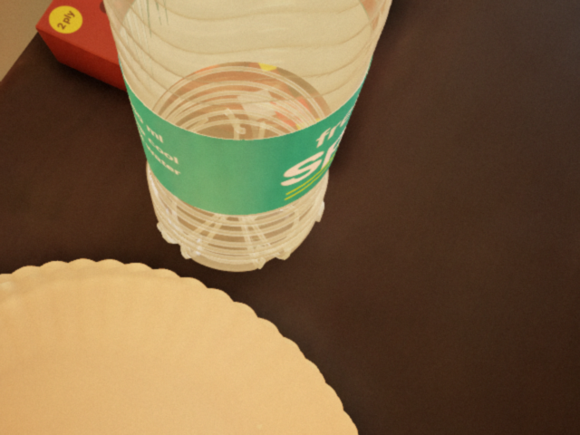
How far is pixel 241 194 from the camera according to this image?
0.545 ft

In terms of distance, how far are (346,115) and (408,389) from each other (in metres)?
0.134

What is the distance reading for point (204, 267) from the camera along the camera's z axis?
249 mm

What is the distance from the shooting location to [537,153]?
0.281 m

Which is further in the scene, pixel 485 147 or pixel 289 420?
pixel 485 147

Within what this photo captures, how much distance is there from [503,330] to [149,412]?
14.8cm

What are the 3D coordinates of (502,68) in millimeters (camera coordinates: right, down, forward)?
(107, -75, 297)

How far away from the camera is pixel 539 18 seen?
0.310 metres

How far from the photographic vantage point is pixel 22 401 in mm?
213

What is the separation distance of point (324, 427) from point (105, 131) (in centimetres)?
16.0

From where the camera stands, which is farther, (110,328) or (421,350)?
(421,350)

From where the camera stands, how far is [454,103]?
0.942 feet

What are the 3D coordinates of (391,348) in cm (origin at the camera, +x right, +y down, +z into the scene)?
(4.2, 5.4, 24.3)

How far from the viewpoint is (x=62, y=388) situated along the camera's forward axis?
21.5cm

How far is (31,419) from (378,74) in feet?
0.695

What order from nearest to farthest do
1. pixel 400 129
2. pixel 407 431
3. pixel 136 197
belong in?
pixel 407 431 → pixel 136 197 → pixel 400 129

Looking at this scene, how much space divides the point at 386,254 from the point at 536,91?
118 millimetres

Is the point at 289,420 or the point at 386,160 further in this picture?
the point at 386,160

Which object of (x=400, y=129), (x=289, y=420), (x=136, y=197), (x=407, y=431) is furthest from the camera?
(x=400, y=129)

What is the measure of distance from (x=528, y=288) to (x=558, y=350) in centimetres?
2.8

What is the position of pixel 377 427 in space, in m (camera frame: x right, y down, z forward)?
(0.034, 0.083, 0.232)

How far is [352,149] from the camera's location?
27.4 cm

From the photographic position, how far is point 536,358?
0.809 ft
